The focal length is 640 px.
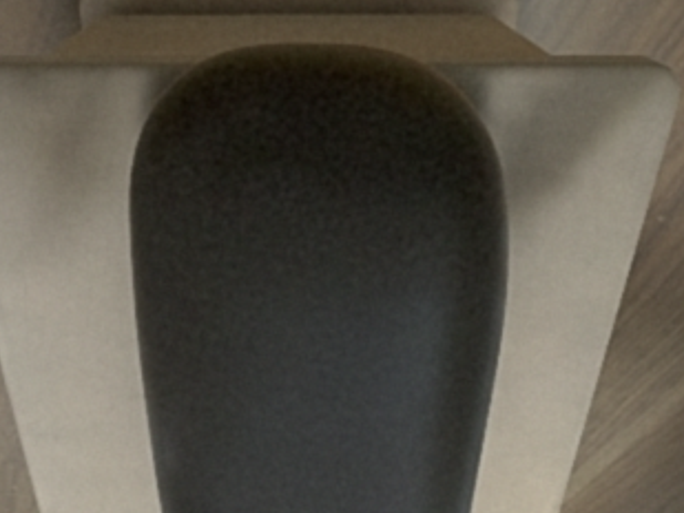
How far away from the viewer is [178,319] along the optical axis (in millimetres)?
109

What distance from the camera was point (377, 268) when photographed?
3.94 inches

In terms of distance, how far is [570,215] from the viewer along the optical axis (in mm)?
141

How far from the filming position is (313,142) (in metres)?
0.094

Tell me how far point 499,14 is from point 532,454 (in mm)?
139

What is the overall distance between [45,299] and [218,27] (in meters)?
0.098

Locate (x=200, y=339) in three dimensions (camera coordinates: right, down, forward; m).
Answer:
(-0.025, 0.014, 0.109)

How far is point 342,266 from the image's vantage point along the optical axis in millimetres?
100

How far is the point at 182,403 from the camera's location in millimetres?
117

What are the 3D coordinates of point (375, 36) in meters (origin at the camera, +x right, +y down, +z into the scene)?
(0.008, -0.065, 0.183)

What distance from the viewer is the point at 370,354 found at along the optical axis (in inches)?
4.20

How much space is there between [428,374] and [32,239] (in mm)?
90

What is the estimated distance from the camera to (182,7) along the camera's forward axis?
20.6cm

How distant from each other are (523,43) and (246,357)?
12.3 cm
